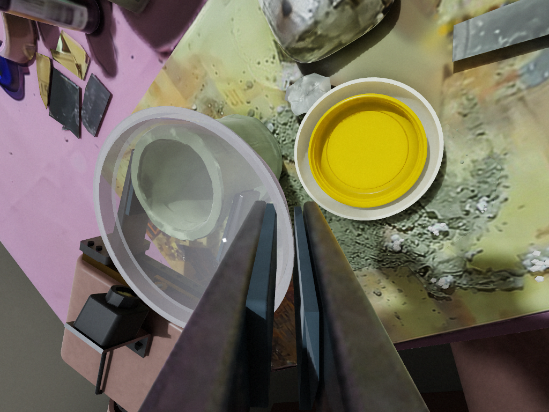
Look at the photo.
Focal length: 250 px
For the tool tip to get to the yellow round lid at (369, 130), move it 0.052 m right, 0.026 m up and 0.095 m forward.
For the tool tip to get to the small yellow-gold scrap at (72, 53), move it 0.207 m left, 0.090 m up and 0.200 m forward.
